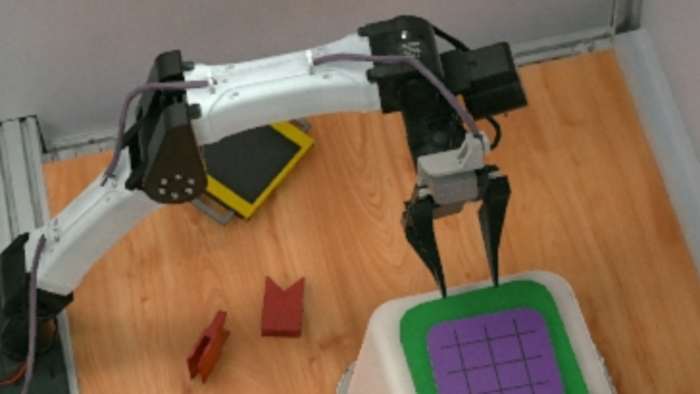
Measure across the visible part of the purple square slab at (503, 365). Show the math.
Real size ≈ 12.1 cm
Opposite edges: (434, 378), (555, 356)
Size in pixels = √((555 - 434)² + (378 - 356)²) = 123 px
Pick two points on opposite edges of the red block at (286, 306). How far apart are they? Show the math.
Real size ≈ 4.5 cm
Opposite edges: (263, 304), (303, 308)
Size in pixels = √((303 - 263)² + (308 - 304)²) = 40 px
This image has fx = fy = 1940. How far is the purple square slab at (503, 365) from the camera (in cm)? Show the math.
Distance from the camera = focal length · real size / size in pixels = 1940 · 12.1 / 123 = 190.8 cm
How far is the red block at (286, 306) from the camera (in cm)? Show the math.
Distance from the camera = focal length · real size / size in pixels = 1940 · 4.5 / 40 = 218.2 cm
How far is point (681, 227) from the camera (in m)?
2.191
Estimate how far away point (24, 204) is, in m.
2.278
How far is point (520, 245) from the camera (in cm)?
219.7
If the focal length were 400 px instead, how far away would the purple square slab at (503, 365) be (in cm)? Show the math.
Distance from the camera = focal length · real size / size in pixels = 400 · 12.1 / 123 = 39.3 cm
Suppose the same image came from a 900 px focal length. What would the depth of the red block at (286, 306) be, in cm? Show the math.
Distance from the camera = focal length · real size / size in pixels = 900 · 4.5 / 40 = 101.2 cm
